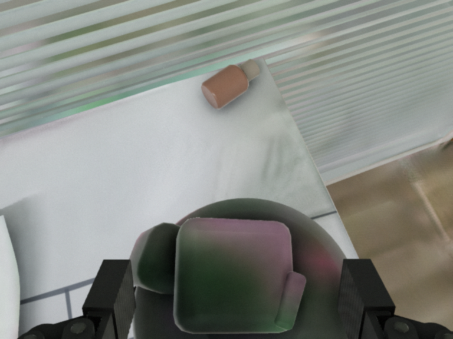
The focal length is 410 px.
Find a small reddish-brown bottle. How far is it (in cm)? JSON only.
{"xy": [219, 93], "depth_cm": 36.8}
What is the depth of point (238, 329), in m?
0.121
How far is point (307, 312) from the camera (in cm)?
13.5
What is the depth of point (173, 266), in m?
0.139
